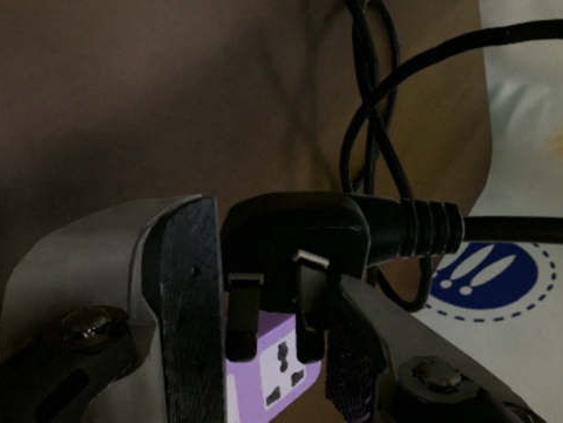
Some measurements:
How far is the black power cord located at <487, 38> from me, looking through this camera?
roughly 6.4 in
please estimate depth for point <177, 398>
roughly 2.9 in
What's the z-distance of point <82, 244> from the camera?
roughly 2.5 in
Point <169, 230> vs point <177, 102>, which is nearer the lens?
point <169, 230>
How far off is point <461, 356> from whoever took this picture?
roughly 2.8 in
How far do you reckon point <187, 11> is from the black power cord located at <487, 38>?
roughly 4.9 in
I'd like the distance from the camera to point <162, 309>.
roughly 2.4 in
